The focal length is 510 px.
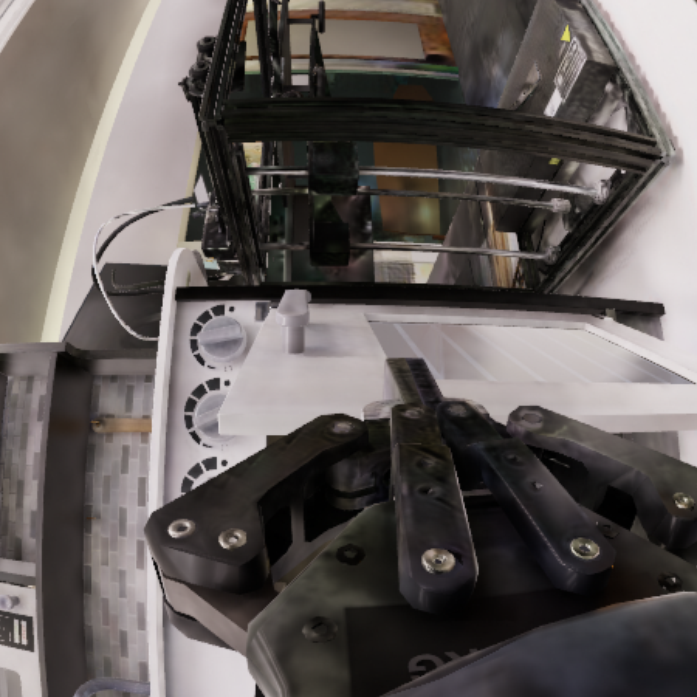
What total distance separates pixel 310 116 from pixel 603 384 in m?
0.33

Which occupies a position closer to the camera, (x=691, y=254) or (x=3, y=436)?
(x=691, y=254)

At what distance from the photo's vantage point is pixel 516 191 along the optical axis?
2.401 feet

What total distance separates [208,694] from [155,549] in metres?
0.39

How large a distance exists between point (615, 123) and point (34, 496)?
973 millimetres

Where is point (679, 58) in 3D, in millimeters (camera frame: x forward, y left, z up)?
(410, -357, 319)

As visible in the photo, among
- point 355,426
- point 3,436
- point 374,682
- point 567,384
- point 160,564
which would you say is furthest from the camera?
point 3,436

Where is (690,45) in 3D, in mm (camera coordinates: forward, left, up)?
(387, -358, 324)

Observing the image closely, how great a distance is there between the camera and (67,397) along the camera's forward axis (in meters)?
0.62

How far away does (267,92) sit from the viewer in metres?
0.84

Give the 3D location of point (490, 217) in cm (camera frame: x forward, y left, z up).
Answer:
(107.3, -31.2, 29.1)

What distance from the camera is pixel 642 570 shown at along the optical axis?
0.243 ft

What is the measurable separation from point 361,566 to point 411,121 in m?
0.43

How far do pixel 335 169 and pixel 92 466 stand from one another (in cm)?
53.1

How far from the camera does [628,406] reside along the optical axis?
0.22 metres

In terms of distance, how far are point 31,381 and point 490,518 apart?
2.644 feet

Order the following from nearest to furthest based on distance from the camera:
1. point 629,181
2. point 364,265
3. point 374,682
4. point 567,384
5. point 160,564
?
point 374,682 → point 160,564 → point 567,384 → point 629,181 → point 364,265

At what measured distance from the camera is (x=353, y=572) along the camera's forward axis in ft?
0.25

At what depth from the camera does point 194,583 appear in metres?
0.08

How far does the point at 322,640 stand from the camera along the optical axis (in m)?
0.06

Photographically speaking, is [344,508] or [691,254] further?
[691,254]

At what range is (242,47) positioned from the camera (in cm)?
47.3

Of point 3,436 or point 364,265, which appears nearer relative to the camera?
point 3,436
